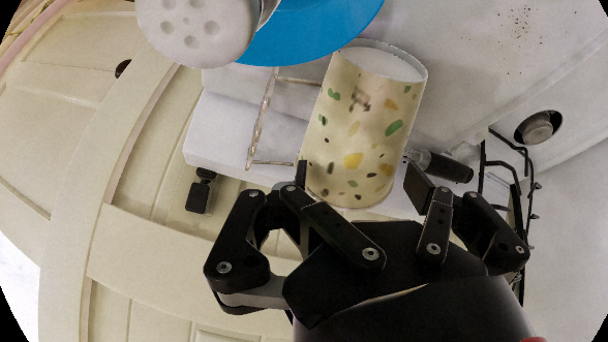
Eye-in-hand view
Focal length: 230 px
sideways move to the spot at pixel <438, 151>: Right 5 in
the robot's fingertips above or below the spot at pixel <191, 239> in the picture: Above
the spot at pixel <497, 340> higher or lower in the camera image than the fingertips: Lower
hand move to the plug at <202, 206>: Left 6 in; down 3 in; forward 1 in
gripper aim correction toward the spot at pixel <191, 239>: Left 7 in; down 4 in
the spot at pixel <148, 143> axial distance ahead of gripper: 4 in
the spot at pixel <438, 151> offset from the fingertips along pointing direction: 3 in
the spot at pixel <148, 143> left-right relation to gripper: Left
